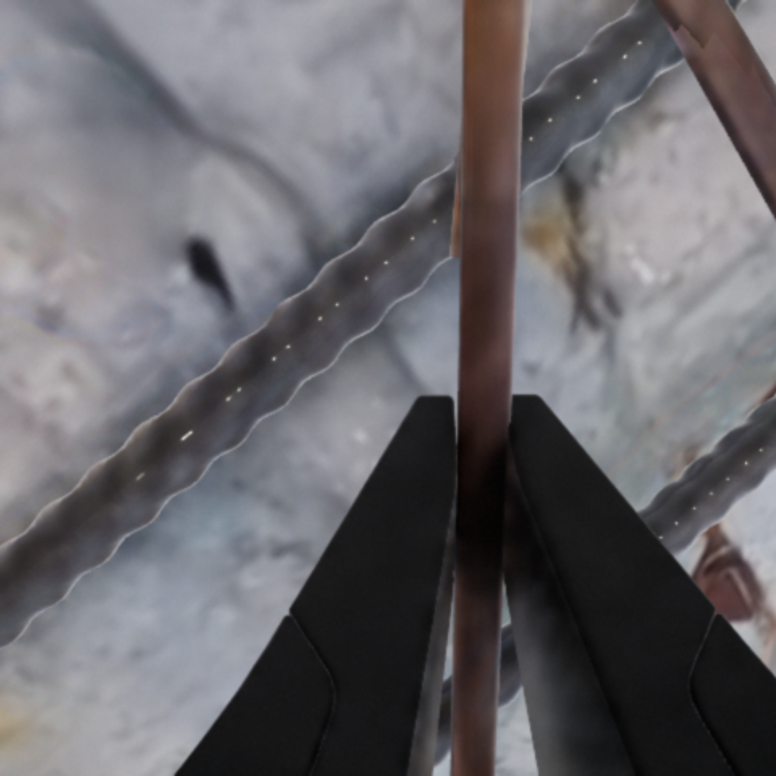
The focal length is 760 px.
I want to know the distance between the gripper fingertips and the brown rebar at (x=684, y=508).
2.8 inches
